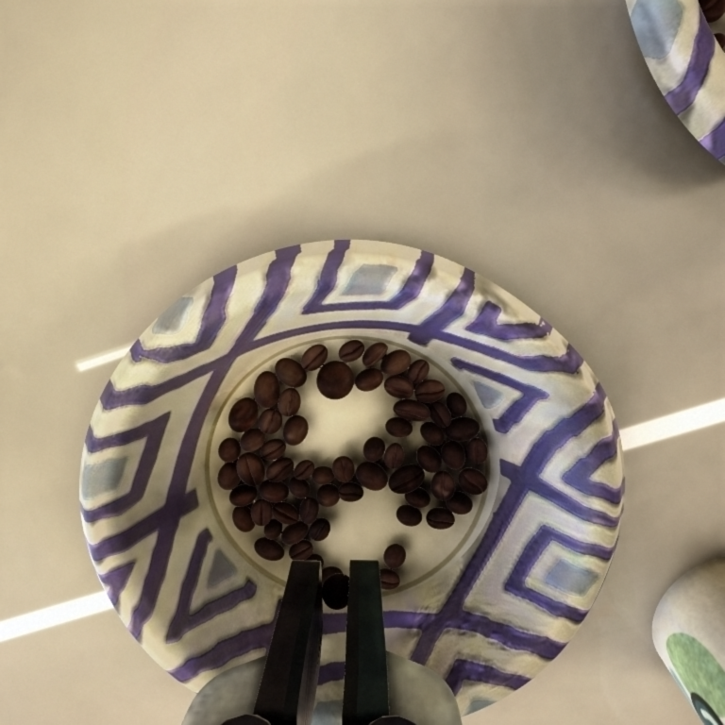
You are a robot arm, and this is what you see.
Which sits further from the lens, the point at (558, 680) or the coffee bean at (467, 480)? Answer in a sentence.
=> The point at (558, 680) is the farther one.
How far does the point at (322, 53) lie from the point of view of this shot? Tell me briefly.
=> About 116 millimeters from the camera.
For this image, determine the depth of the point at (529, 594). Tell me briefly.
=> Maybe 122 millimeters.
Find the distance between the coffee bean at (467, 480) and the point at (266, 92). Tell me briefly.
=> 139 millimeters
If I'm looking through this camera, how far away is the point at (224, 659)? Tell me briefly.
=> Roughly 123 millimeters.
How far does the point at (32, 496) lie from the point of view of this shot? Tell me briefly.
=> Roughly 145 millimeters.
